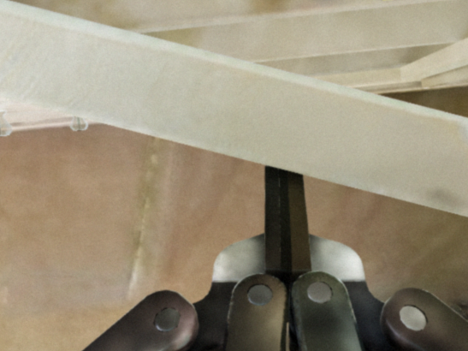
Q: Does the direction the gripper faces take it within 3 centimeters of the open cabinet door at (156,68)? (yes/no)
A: no
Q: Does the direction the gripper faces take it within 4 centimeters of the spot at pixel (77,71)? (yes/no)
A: no
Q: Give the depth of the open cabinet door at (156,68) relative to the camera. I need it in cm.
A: The camera is separated from the open cabinet door at (156,68) by 11.9 centimeters.
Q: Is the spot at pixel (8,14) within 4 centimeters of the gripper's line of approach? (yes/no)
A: no
